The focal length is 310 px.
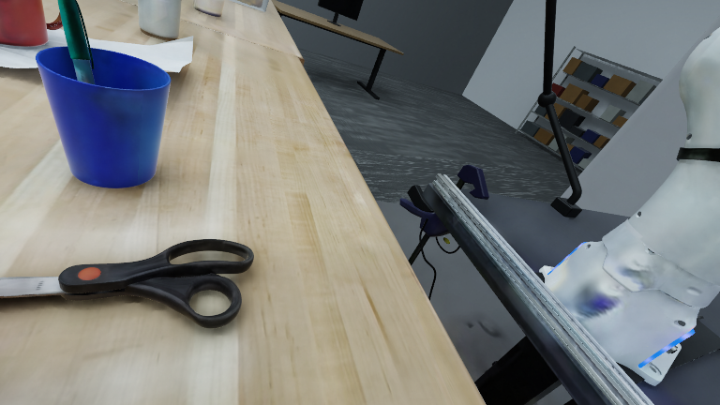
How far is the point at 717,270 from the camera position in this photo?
32.2 cm

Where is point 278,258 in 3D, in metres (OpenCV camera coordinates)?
(-0.072, 0.049, 0.276)

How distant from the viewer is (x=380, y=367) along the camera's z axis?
0.746ft

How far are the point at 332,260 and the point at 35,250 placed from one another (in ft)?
0.69

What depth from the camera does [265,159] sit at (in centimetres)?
40.1

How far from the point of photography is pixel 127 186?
0.28m

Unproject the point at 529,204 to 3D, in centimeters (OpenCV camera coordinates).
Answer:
(41.4, 0.6, 76.1)

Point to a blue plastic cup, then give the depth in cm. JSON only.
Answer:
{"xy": [100, 122], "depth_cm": 23.0}

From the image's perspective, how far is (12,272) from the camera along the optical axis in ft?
0.62

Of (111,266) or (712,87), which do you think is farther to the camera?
(712,87)

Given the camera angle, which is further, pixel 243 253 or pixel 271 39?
pixel 271 39

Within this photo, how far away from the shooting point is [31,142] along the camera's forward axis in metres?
0.28

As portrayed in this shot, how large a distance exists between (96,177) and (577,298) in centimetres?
54.9

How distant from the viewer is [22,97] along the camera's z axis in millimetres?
327

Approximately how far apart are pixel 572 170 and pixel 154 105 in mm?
878

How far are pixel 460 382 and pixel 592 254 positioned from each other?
1.004 ft

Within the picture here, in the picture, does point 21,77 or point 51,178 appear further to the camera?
point 21,77

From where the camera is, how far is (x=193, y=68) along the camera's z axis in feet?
1.85
